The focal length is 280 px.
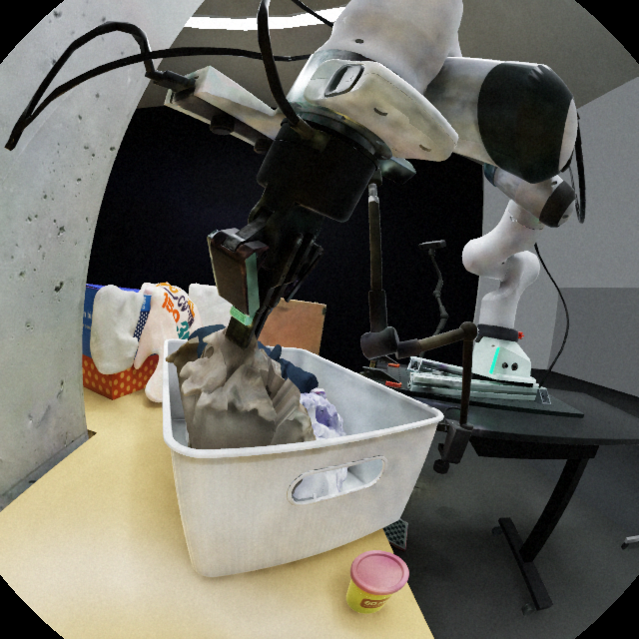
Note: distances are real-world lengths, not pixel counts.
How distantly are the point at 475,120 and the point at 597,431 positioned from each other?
0.753m

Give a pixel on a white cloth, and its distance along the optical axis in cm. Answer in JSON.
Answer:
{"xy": [105, 333], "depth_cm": 43.2}

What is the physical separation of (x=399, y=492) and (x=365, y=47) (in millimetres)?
408

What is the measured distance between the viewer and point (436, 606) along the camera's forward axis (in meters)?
0.585

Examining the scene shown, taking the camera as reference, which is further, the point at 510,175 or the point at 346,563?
the point at 510,175

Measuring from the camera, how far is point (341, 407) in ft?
1.520

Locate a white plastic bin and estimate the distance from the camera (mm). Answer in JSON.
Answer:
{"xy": [235, 529], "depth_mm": 176}

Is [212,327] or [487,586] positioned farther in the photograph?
[487,586]

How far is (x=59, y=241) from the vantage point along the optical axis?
0.241 meters

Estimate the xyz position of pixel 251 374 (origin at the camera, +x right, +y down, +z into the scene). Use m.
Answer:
(-0.053, 0.043, 0.212)

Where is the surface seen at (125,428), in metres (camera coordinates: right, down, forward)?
(-0.347, 0.195, 0.394)

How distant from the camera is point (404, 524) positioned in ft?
3.603

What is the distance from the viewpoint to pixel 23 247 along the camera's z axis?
179mm

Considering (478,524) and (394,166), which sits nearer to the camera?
(394,166)

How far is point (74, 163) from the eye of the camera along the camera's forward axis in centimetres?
22.4

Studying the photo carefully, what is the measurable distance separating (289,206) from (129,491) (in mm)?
376

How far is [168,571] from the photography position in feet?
0.534

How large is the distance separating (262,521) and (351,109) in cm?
28.9

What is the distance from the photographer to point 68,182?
0.226 m
